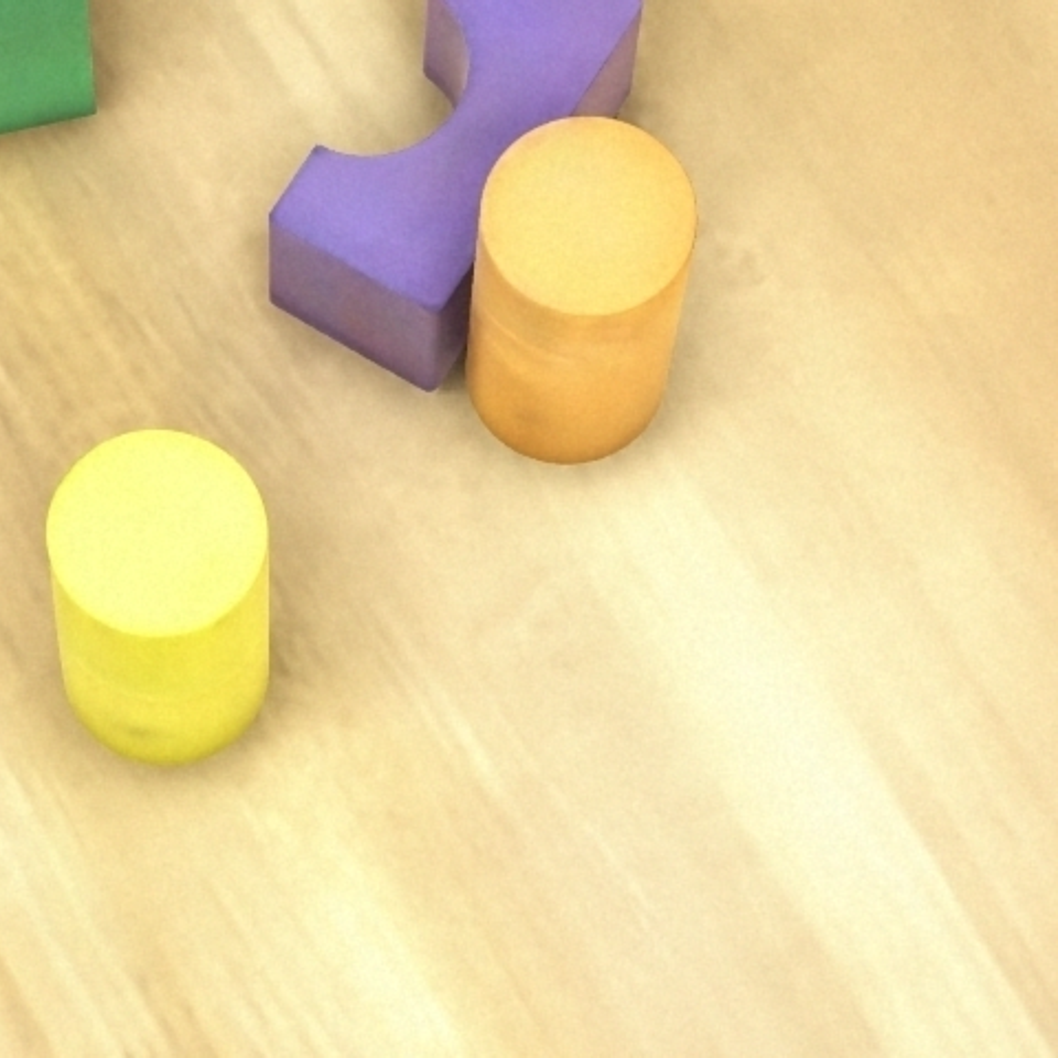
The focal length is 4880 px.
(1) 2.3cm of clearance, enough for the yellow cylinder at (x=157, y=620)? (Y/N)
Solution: N.
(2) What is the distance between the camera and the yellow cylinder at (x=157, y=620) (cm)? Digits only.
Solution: 83.3
